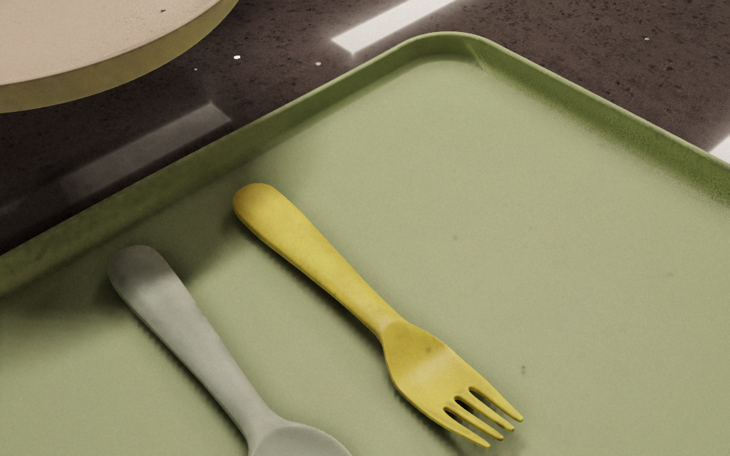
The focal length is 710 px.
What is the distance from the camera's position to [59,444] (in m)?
0.24

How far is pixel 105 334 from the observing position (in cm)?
27.4

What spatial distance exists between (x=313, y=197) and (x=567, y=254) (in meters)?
0.11

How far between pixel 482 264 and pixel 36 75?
0.18m

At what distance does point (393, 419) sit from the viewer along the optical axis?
0.799 ft

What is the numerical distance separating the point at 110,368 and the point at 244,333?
50 mm

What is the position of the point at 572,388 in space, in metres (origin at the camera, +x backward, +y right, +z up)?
(-0.248, 0.072, -0.056)

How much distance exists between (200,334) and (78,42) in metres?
0.13

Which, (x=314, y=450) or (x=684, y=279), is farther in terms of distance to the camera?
(x=684, y=279)

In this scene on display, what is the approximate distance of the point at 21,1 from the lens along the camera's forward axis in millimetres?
314

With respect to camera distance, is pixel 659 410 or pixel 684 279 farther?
pixel 684 279

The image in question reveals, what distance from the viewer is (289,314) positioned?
27.6 centimetres

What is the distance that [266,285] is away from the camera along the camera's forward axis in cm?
28.6

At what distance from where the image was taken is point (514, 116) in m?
0.35

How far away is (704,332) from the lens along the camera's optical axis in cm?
26.1

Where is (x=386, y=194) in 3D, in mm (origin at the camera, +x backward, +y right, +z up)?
(-318, 9, 15)

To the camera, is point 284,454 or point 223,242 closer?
point 284,454
